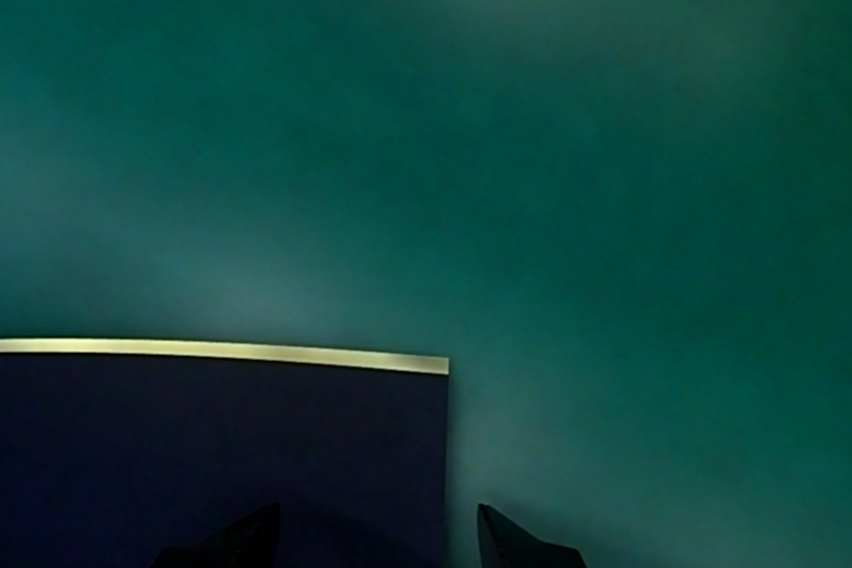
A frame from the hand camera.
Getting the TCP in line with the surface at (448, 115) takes 0.016 meters to the right and 0.088 meters up.
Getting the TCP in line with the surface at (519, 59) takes 0.035 meters to the right and 0.103 meters up.
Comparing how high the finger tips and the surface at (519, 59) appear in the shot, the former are lower.
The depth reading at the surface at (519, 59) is 0.180 meters.
